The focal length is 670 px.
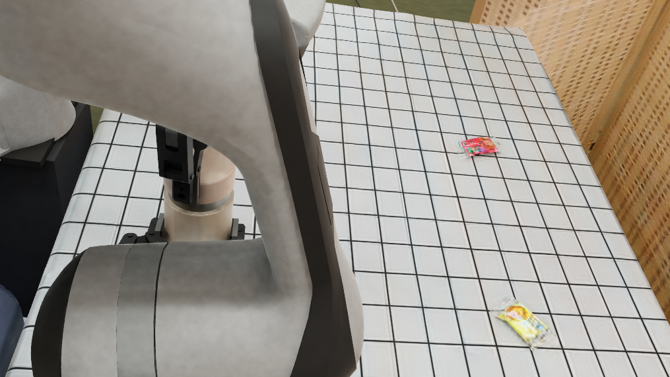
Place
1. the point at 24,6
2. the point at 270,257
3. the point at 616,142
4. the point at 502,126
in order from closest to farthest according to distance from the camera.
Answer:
the point at 24,6
the point at 270,257
the point at 502,126
the point at 616,142

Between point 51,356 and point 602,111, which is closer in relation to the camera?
point 51,356

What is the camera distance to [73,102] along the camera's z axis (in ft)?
3.027

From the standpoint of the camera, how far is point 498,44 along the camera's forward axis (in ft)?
4.089

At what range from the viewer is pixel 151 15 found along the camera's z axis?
9.10 inches

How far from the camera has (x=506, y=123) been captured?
1054mm

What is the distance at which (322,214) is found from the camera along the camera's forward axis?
1.050 ft

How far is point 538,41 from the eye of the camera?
161.9 centimetres

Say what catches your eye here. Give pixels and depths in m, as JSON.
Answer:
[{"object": "yellow wrapped candy", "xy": [539, 330], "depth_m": 0.748}, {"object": "red wrapped candy", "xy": [476, 145], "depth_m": 0.985}]

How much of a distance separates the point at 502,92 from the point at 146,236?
0.707 metres

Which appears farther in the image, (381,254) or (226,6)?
(381,254)

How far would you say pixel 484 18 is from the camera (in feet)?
5.757

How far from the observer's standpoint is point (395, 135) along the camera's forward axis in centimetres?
98.7

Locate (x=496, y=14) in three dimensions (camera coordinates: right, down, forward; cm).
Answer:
(41.7, -44.9, 171.4)

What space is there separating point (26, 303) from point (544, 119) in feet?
2.807

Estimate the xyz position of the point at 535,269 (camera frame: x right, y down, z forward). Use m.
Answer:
(0.248, 0.100, 0.825)

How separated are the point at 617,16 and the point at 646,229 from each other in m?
0.461

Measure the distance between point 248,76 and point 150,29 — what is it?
42mm
